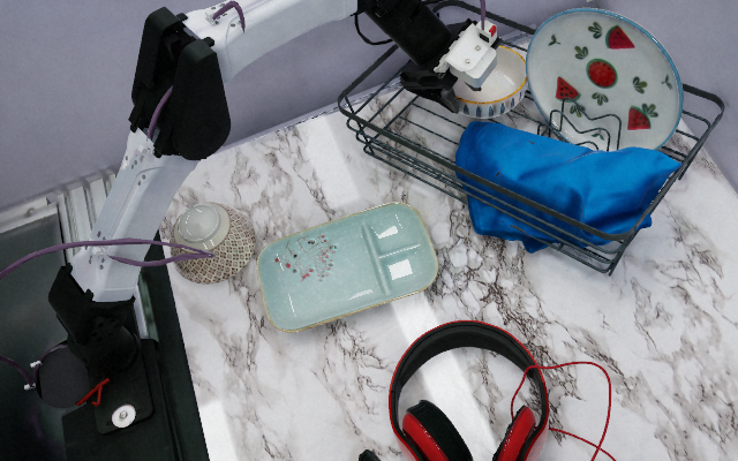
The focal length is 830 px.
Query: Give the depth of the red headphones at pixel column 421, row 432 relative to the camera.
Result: about 84.5 centimetres
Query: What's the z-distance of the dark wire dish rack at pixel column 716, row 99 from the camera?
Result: about 96.7 centimetres
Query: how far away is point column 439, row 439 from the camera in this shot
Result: about 83.8 centimetres
